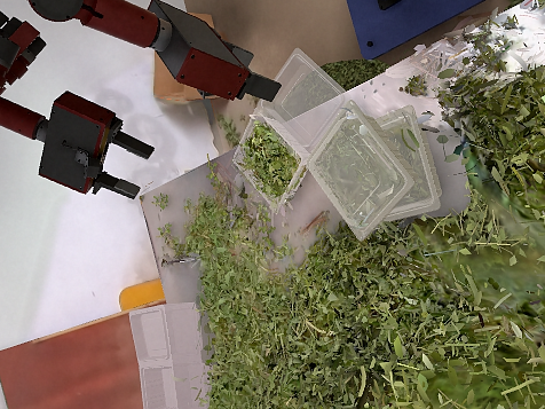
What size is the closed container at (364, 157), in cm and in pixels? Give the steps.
Actual span ≈ 10.1 cm
Edges: (326, 193), (392, 142)
Apparent span = √((392 − 326)² + (193 − 142)²) = 83 px
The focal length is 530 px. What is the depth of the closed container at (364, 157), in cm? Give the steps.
Distance = focal length × actual span ÷ apparent span = 530 × 10.1 ÷ 83 = 64.5 cm
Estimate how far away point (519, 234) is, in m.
0.609
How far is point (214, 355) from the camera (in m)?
1.026
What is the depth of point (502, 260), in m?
0.626
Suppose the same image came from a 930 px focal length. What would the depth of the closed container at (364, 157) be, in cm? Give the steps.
Distance = focal length × actual span ÷ apparent span = 930 × 10.1 ÷ 83 = 113.2 cm
